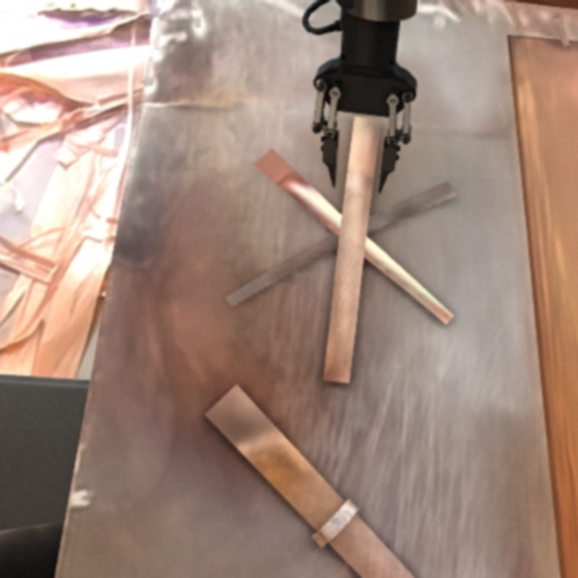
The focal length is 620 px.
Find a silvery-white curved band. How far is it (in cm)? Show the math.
Location: (351, 509)
Opposite edges: (317, 542), (354, 505)
Apparent span = √((354 − 317)² + (542 − 505)²) = 52 px
True span ≈ 4.4 cm
Distance from the camera = focal length × true span ÷ apparent span = 620 × 4.4 ÷ 52 = 52.5 cm
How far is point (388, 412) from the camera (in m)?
0.594
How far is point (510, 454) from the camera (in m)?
0.589
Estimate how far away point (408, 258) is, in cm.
64.2
